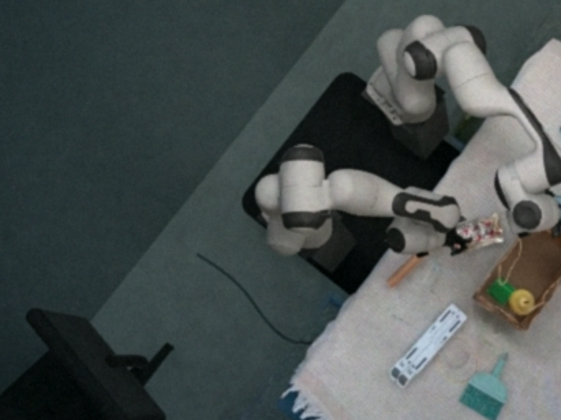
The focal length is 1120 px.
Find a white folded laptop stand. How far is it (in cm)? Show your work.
Location: (430, 337)
Endpoints: (395, 380), (460, 311)
Size in the image = √((460 - 395)² + (380 - 311)²) = 95 px
True size ≈ 27.7 cm
Depth = focal length · true size / size in the image = 1120 · 27.7 / 95 = 326.6 cm
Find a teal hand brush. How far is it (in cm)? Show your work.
Location: (489, 386)
Endpoints: (476, 411), (507, 353)
Size in the image = √((507 - 476)² + (411 - 353)²) = 66 px
True size ≈ 19.0 cm
Depth = focal length · true size / size in the image = 1120 · 19.0 / 66 = 322.4 cm
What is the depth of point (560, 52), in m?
3.477
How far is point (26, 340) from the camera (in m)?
4.163
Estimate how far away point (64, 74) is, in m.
4.397
